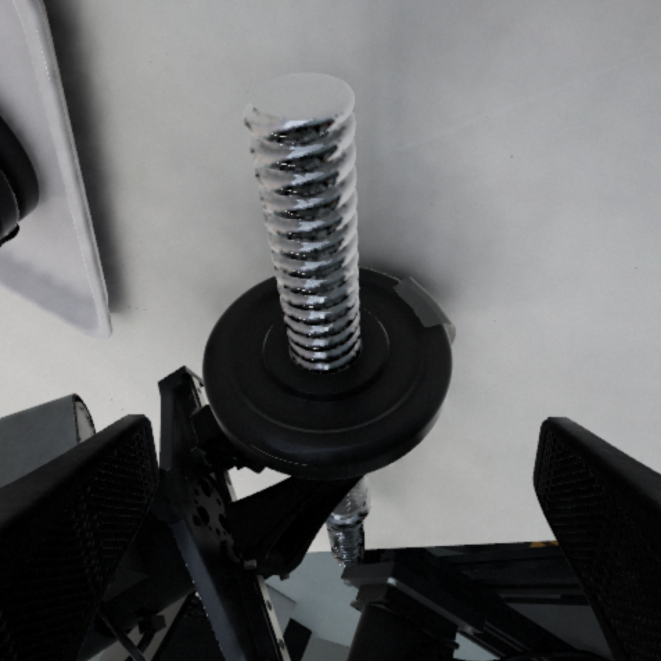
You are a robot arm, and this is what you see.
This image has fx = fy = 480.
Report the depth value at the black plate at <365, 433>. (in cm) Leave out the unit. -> 15.6
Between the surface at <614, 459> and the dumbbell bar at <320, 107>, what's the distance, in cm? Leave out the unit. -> 9.6
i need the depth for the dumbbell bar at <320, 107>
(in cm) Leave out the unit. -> 10.5
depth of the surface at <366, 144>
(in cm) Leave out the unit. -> 16.8
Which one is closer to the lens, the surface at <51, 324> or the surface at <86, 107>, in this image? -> surface at <86, 107>
